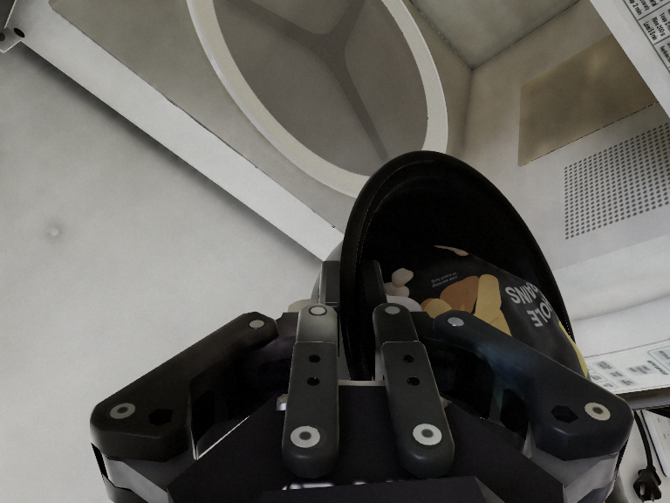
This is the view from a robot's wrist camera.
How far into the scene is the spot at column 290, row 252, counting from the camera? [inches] 17.4 inches
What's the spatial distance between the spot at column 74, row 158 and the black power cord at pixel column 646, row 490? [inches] 30.3 inches
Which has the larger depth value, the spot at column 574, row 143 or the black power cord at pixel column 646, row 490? the black power cord at pixel column 646, row 490
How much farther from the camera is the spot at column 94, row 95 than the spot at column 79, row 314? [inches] 2.1 inches
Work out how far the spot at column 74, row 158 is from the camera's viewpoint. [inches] 13.5 inches
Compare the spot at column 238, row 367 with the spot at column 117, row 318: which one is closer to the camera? the spot at column 238, row 367
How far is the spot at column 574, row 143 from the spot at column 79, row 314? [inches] 15.3 inches
